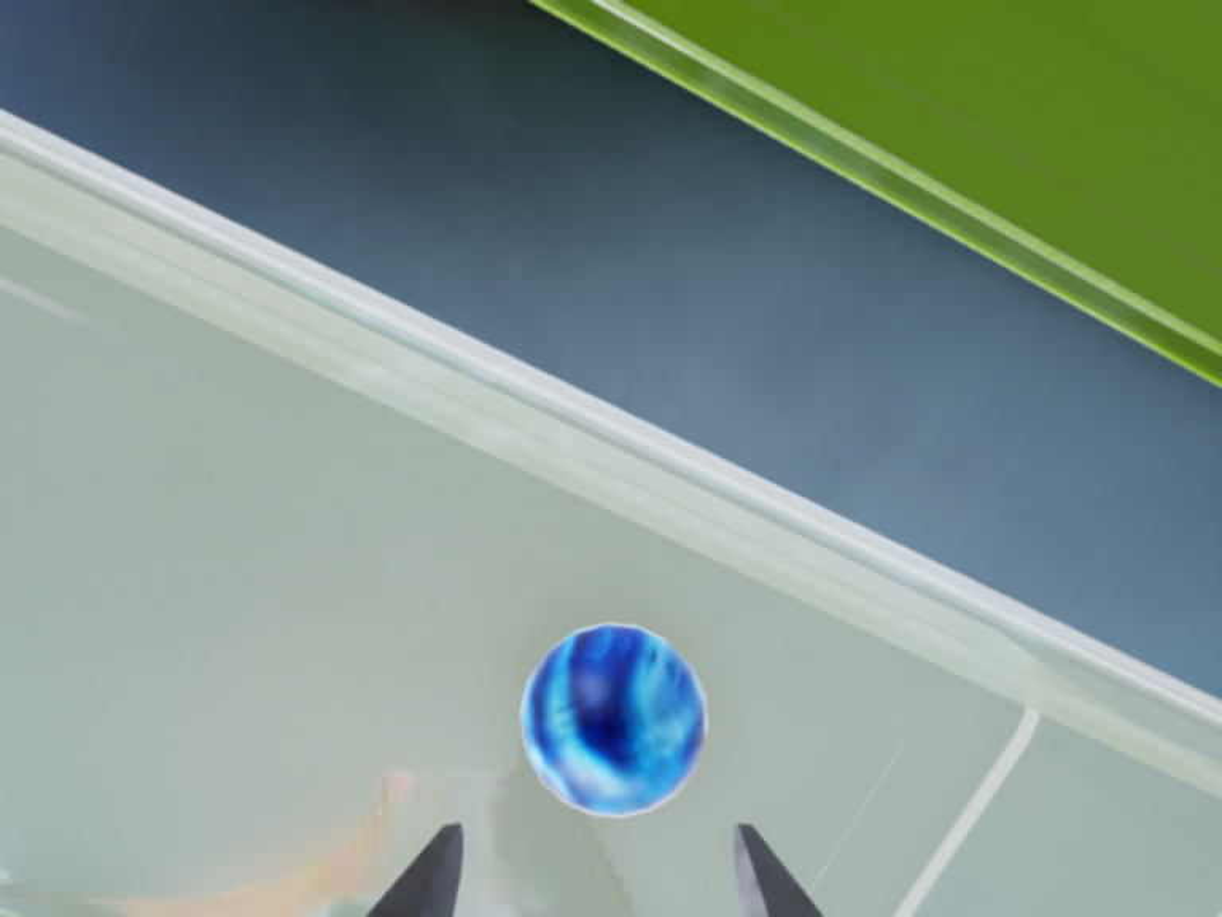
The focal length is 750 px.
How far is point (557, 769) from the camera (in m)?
0.104
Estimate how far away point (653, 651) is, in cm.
10.5
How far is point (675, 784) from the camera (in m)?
0.106
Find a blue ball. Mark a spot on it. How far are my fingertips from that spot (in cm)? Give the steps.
Where the fingertips would meet: at (597, 827), depth ≈ 9.5 cm
Blue ball: at (584, 721), depth ≈ 10.1 cm
Forward = object depth - fingertip depth = 10.1 - 9.5 = 0.6 cm
Right of the fingertips ≈ -0.2 cm
Down from the fingertips ≈ -1.1 cm
Straight-line distance = sqrt(forward^2 + right^2 + down^2) = sqrt(0.6^2 + (-0.2)^2 + (-1.1)^2) = 1.3 cm
